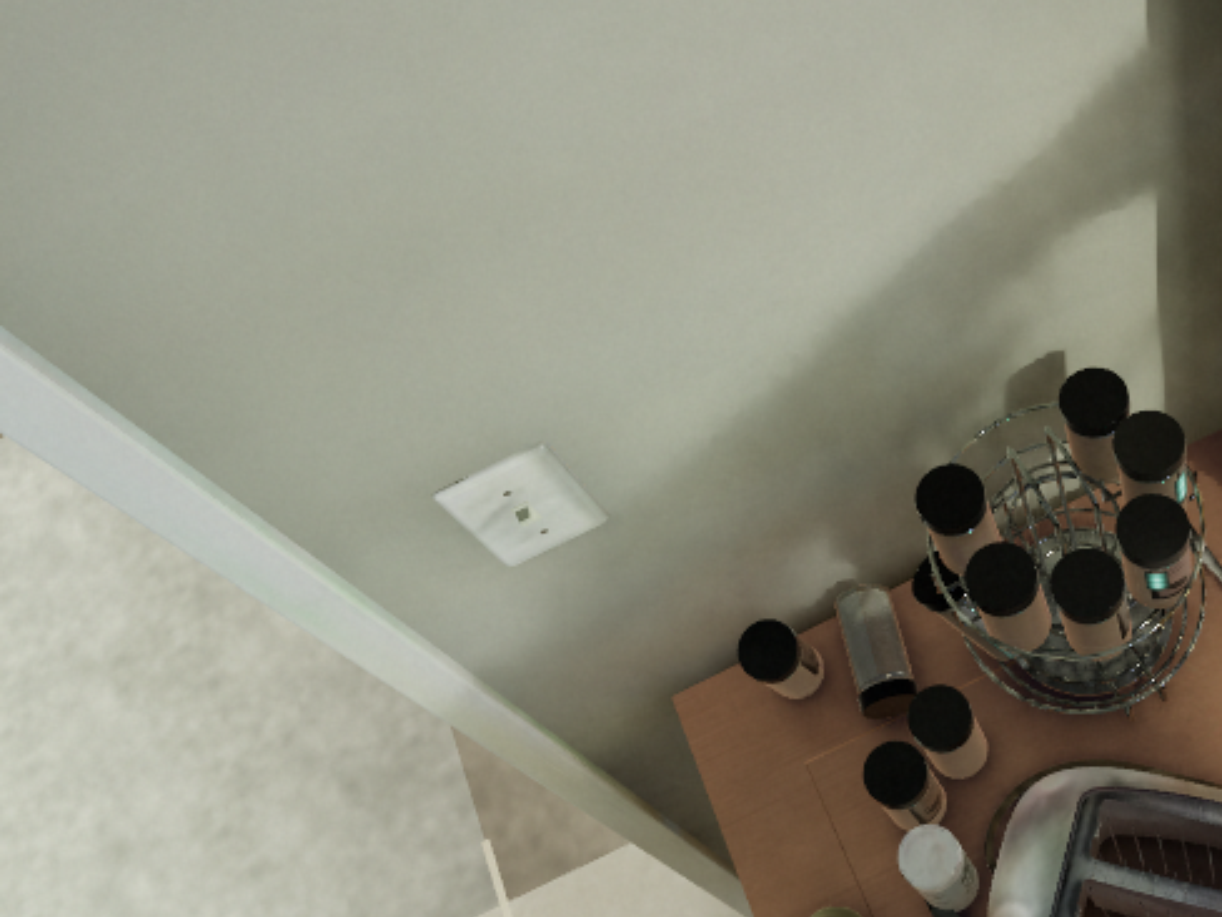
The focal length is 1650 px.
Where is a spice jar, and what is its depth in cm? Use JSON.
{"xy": [895, 782], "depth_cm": 110.7}
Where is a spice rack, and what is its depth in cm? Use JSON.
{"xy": [1150, 645], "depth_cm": 118.3}
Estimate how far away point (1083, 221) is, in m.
0.967
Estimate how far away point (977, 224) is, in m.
0.926
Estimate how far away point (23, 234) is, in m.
0.662
